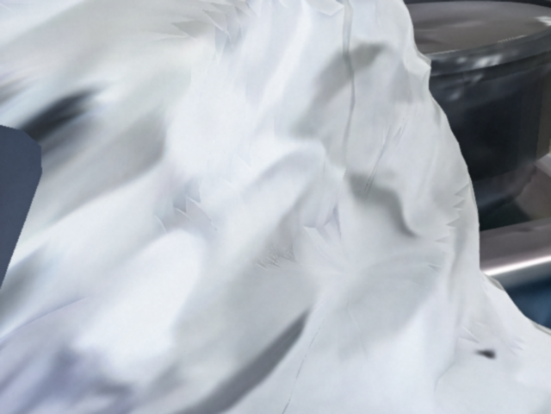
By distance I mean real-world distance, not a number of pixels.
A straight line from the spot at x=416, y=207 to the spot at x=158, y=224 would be 14.5 centimetres long.
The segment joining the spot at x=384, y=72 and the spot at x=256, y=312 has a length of 13.3 centimetres.
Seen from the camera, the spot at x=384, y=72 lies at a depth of 78.3 centimetres.
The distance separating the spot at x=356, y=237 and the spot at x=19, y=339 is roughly 17.1 centimetres.
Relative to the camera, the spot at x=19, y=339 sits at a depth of 75.4 centimetres.
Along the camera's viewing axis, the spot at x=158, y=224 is 74.0 centimetres out.
